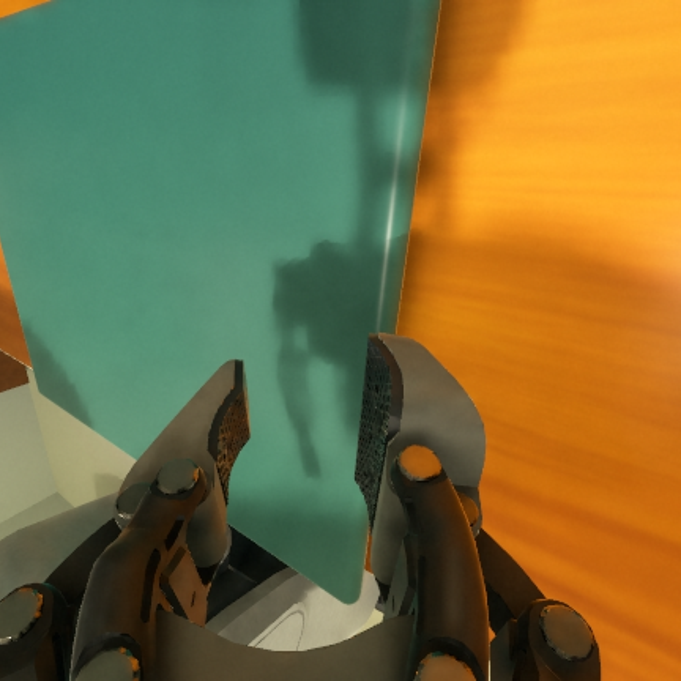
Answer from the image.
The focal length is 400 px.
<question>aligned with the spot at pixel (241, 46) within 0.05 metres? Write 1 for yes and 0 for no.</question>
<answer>0</answer>
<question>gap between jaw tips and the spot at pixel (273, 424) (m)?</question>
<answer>0.107</answer>
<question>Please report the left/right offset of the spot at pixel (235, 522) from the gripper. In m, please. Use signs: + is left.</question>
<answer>0.053</answer>
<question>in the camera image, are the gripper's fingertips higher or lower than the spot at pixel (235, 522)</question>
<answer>higher</answer>
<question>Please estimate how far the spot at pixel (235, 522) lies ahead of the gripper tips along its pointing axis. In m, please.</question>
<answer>0.043</answer>
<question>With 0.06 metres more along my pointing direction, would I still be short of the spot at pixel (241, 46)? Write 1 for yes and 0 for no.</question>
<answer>1</answer>
